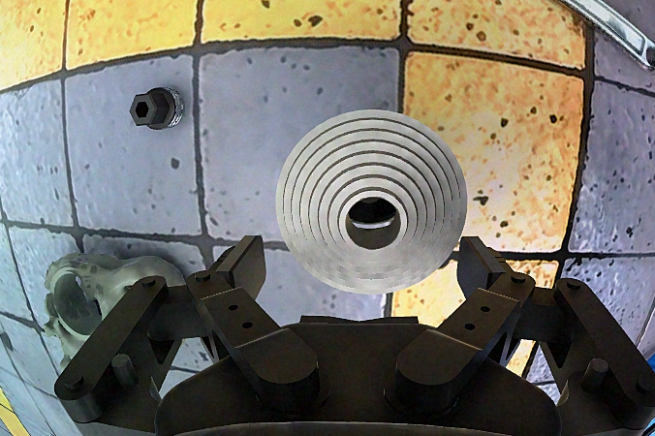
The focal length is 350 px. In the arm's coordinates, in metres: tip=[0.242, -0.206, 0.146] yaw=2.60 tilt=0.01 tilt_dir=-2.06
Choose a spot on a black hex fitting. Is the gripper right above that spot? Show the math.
Black hex fitting: at (161, 108)
Spot straight below the gripper: (362, 213)
Offset right in the picture: about -0.139 m
Offset up in the picture: about 0.070 m
Picture right, in the arm's axes = (cos(yaw), sin(yaw)) = (cos(2.60), sin(2.60)) = (-0.857, 0.516)
Picture up, in the arm's axes = (-sin(yaw), cos(yaw)) = (-0.516, -0.857)
Move = offset right * picture right + offset up * picture up = -0.139 * (-0.857, 0.516) + 0.070 * (-0.516, -0.857) = (0.083, -0.132) m
New position = tip + move = (0.242, -0.206) + (0.083, -0.132) = (0.325, -0.338) m
Distance to move = sqrt(0.083^2 + (-0.132)^2) = 0.156 m
Lined up (within 0.02 m)? 0.156 >= 0.02, so no
